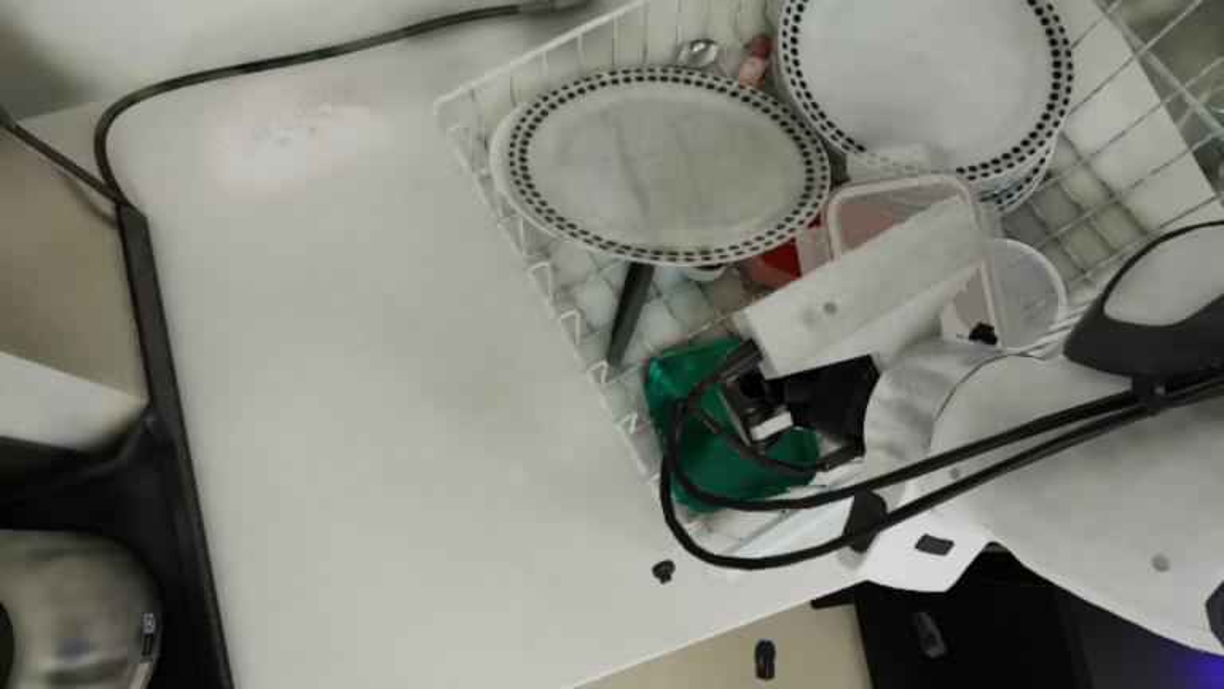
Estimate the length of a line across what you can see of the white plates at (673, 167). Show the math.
Real size ≈ 26.0 cm
Edge pixels: (505, 167), (828, 167)
Size in the image = 828 - 505 = 323 px
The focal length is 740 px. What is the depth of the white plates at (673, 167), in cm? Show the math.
Depth = focal length · real size / size in the image = 740 · 26.0 / 323 = 59.6 cm
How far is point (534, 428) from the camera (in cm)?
62.7
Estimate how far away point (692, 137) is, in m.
0.64
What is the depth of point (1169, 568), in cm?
23.7
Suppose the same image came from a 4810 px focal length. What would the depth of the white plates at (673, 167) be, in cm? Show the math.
Depth = focal length · real size / size in the image = 4810 · 26.0 / 323 = 387.2 cm
